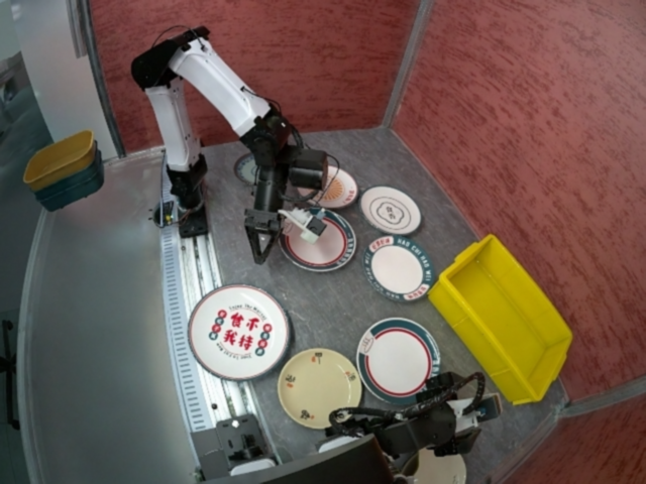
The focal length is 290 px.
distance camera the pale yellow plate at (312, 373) 0.491 m from the camera.
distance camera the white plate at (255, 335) 0.517 m from the camera.
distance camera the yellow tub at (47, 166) 0.578 m from the camera.
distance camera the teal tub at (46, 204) 0.545 m from the camera.
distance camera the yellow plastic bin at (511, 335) 0.588 m from the camera.
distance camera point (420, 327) 0.562 m from the camera.
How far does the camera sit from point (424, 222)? Around 0.771 m.
